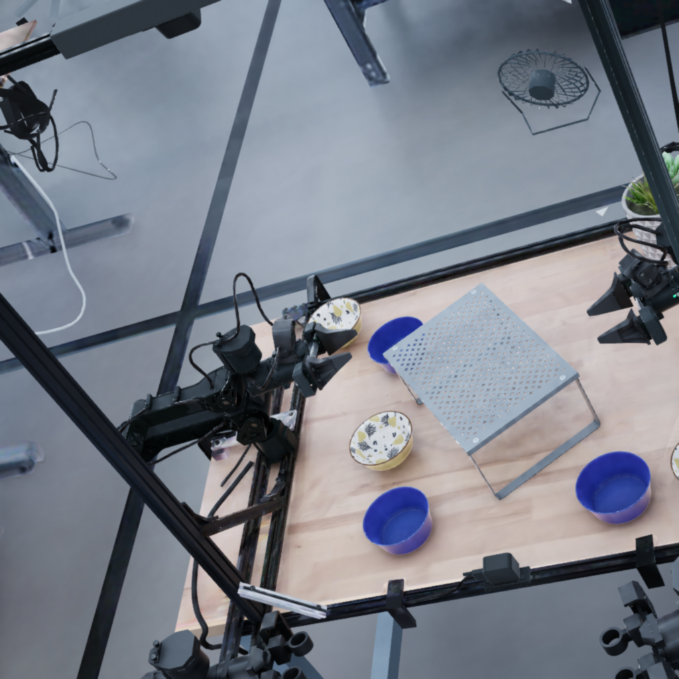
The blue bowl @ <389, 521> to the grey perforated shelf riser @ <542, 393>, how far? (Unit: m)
0.36 meters
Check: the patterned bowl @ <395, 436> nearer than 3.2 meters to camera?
yes
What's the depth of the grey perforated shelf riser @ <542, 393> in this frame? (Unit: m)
2.07 meters
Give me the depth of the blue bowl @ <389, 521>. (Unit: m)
2.22 meters
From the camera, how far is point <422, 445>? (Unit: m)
2.31 meters
